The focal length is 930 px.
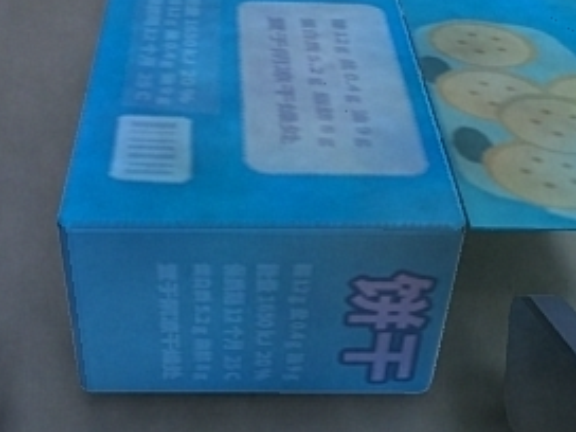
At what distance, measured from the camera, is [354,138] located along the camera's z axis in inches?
5.90

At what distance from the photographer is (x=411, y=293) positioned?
144mm

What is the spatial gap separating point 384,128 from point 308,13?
3.9 cm

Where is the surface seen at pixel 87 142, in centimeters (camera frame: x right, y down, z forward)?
(-3.2, -1.2, 14.6)

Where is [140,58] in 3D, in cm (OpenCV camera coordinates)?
(-2.7, -2.9, 16.5)

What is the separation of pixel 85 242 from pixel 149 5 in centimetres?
6.5

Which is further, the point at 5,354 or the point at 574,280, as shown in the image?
the point at 574,280

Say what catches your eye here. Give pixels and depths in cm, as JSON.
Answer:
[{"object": "blue food package", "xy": [227, 56], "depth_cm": 16.7}]

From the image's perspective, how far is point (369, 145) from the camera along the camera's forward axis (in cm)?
14.9

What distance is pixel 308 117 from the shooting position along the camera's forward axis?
15.4cm

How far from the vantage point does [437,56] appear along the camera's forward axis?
17.0cm

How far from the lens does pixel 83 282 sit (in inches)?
5.47

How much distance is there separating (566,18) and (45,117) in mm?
118

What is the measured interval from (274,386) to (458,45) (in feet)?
0.234

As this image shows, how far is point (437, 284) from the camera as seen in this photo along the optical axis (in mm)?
143

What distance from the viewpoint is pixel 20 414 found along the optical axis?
6.04 inches

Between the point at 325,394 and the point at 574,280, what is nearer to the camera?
the point at 325,394
